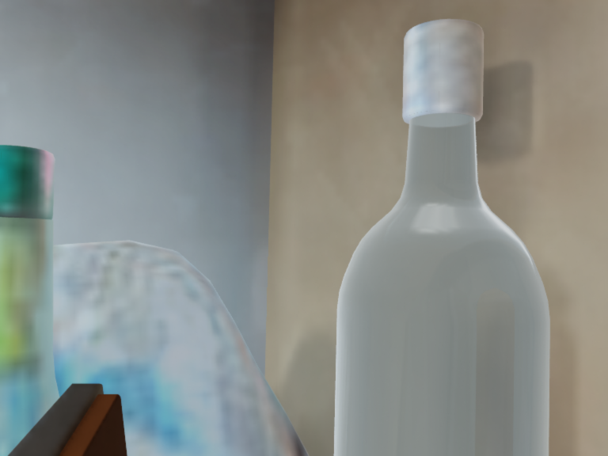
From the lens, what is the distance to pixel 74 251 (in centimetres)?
23.0

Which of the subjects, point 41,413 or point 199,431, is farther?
point 199,431

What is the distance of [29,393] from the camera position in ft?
0.560

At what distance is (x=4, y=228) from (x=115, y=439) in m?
0.120

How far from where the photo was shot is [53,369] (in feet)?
0.600

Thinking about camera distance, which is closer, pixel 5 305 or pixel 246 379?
pixel 5 305

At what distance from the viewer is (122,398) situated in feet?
0.690

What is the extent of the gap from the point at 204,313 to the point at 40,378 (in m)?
0.080

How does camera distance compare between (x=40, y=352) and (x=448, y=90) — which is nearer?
(x=40, y=352)

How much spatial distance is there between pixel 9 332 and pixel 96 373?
4.9 cm

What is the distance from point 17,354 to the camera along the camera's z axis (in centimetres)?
17.0

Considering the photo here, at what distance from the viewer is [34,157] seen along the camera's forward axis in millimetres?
175

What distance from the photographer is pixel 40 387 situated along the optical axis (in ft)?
0.572

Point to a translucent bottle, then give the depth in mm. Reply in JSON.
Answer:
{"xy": [464, 288], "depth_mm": 190}

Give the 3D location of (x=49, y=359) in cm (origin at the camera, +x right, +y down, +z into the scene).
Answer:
(-8.6, 4.4, 18.0)

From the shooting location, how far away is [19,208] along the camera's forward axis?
6.76 inches

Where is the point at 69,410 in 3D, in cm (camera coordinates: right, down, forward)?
(-3.1, 2.4, 7.2)

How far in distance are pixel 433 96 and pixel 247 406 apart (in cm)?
15.8
